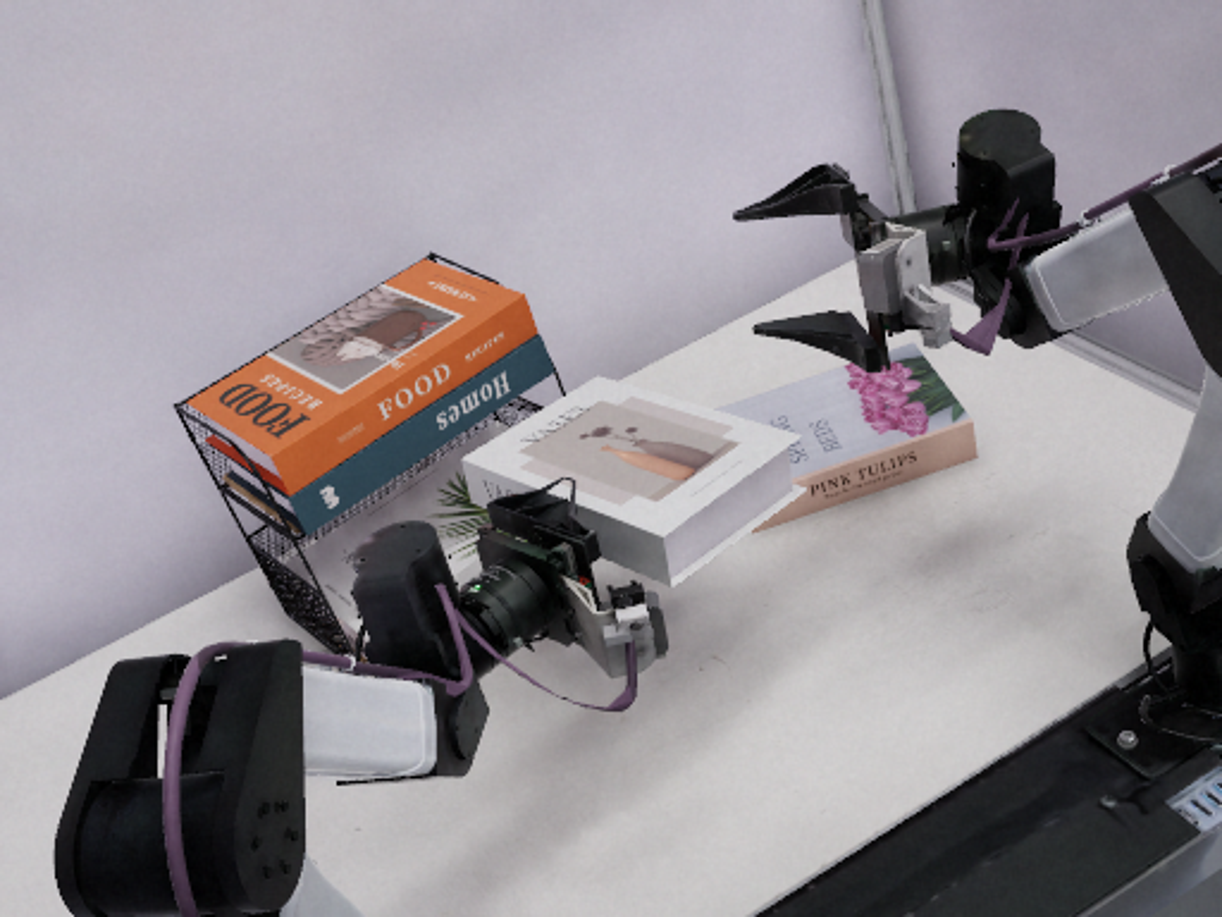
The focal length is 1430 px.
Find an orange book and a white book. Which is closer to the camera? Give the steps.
Orange book: pixel (383, 357), depth ≈ 125.0 cm
White book: pixel (707, 481), depth ≈ 104.0 cm
Depths: 104.0 < 125.0
Closer: white book
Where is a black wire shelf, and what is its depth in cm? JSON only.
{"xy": [297, 605], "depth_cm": 136.6}
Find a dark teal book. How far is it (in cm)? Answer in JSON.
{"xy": [421, 431], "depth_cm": 123.9}
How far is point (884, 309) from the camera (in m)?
0.964
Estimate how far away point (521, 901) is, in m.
1.043
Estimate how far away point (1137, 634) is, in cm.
108.7
